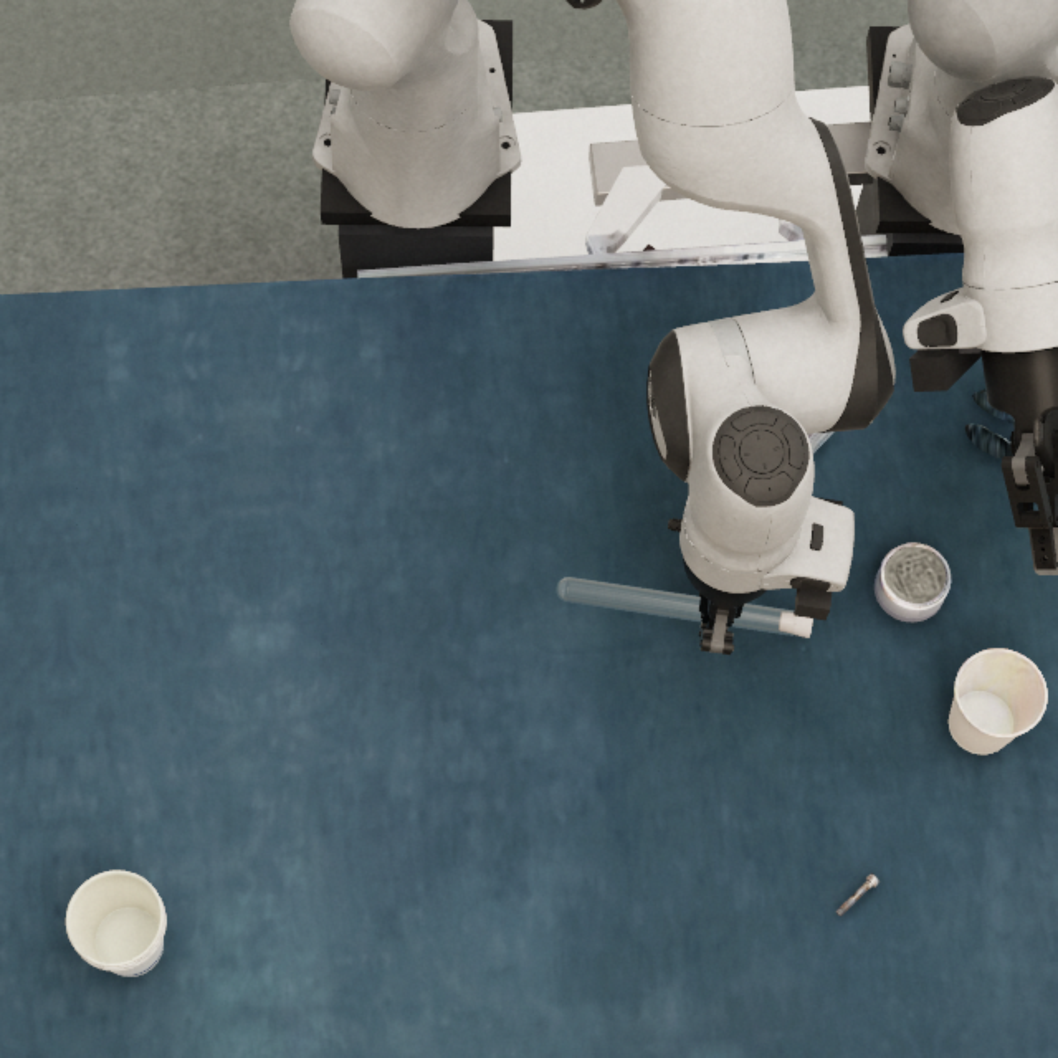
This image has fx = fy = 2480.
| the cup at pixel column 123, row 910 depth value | 2.0 meters |
